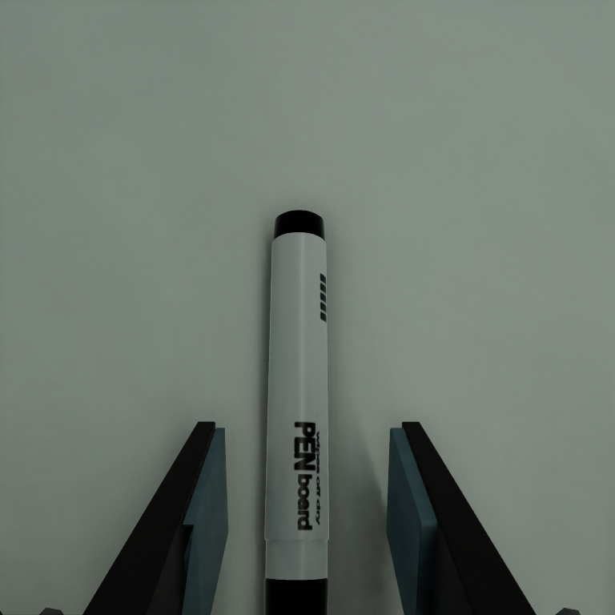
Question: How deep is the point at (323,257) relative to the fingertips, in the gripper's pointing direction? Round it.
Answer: 0.04 m.

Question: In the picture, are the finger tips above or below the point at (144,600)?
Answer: Above.

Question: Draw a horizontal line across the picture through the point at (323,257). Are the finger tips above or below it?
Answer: Below.

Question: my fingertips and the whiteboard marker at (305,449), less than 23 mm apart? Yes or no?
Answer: yes

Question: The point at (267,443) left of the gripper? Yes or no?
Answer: yes

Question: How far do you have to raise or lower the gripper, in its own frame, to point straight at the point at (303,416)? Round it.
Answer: Up by 0.01 m.

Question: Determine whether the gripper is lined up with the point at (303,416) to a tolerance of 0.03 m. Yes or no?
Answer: yes

